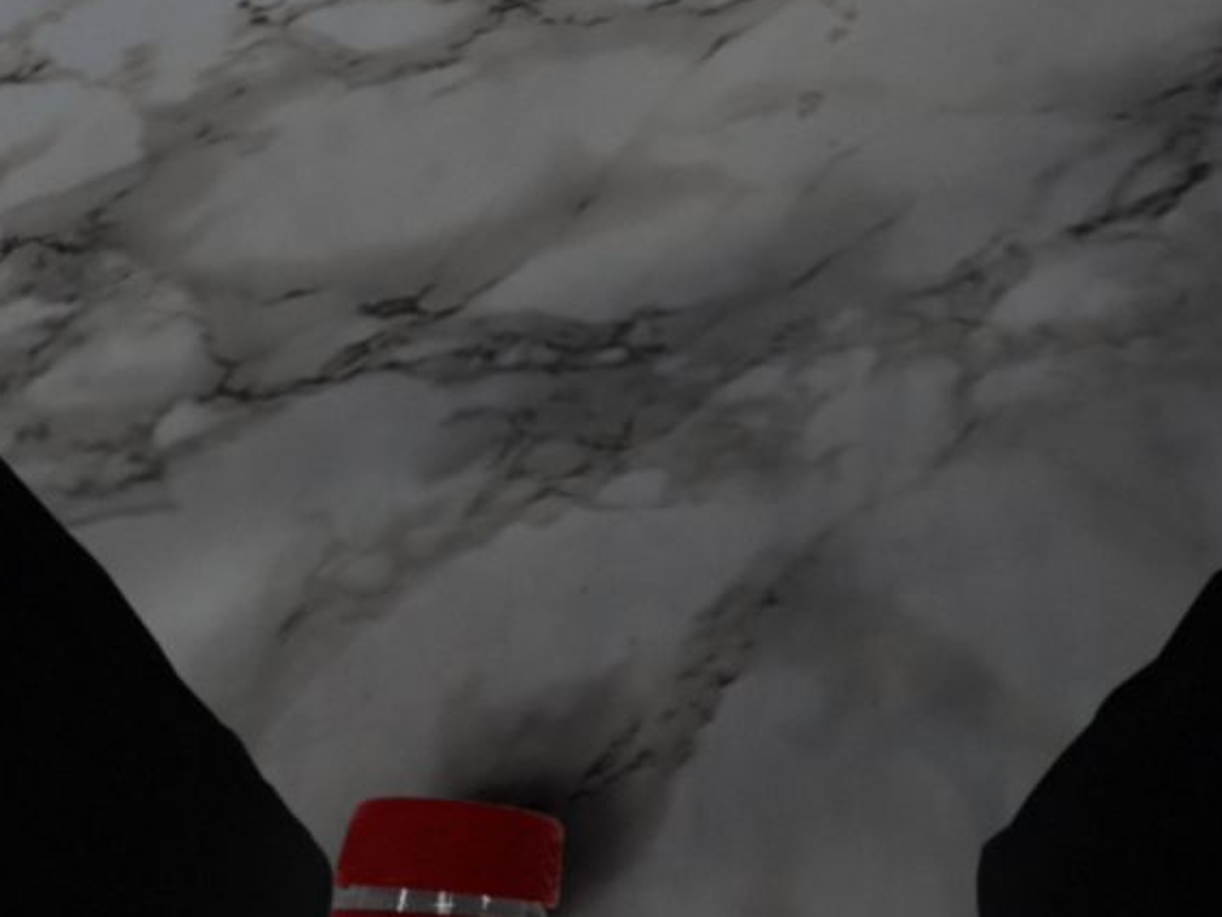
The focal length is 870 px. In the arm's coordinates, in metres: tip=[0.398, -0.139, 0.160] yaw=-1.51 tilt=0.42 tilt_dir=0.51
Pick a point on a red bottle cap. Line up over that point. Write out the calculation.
Red bottle cap: pixel (381, 853)
Spot straight below the gripper: (736, 805)
Error right in the picture ≈ -0.044 m
Error up in the picture ≈ -0.004 m
Picture right, in the arm's axes = (cos(yaw), sin(yaw)) = (cos(-1.51), sin(-1.51)) = (0.061, -0.998)
Picture up, in the arm's axes = (-sin(yaw), cos(yaw)) = (0.998, 0.061)
Move = error right × picture right + error up × picture up = -0.044 × (0.061, -0.998) + (-0.004) × (0.998, 0.061) = (-0.007, 0.044) m
Target = tip + move = (0.398, -0.139) + (-0.007, 0.044) = (0.391, -0.095) m
Distance to move = √((-0.007)² + 0.044²) = 0.045 m
Already lined up (within 0.02 m)? 0.045 ≥ 0.02, so no
